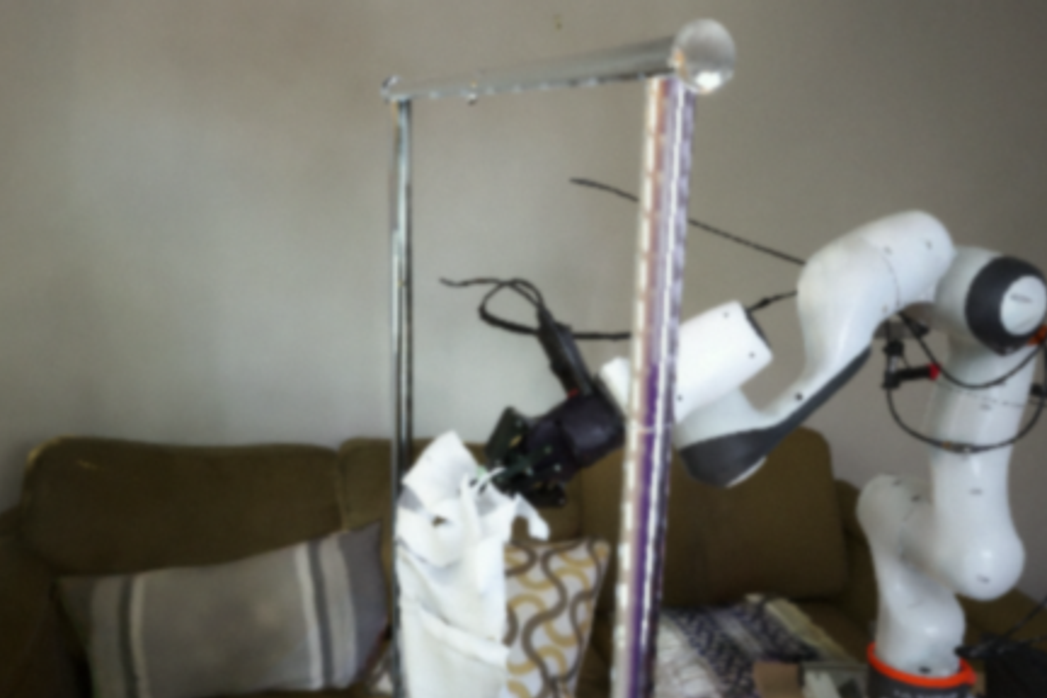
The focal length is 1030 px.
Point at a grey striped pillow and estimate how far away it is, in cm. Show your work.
Pixel: (342, 597)
Opposite edges: (87, 654), (387, 597)
Apparent size = √((387 − 87)² + (654 − 597)²) = 305 px
Actual size ≈ 59.7 cm
Depth = focal length × actual size ÷ apparent size = 1030 × 59.7 ÷ 305 = 201.6 cm
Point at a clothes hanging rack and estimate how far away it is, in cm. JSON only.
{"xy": [667, 149], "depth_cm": 51.5}
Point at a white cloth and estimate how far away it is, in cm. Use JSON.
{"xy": [459, 655], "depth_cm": 102.4}
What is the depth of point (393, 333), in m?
1.220
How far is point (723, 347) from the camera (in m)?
1.035
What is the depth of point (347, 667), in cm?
213.0
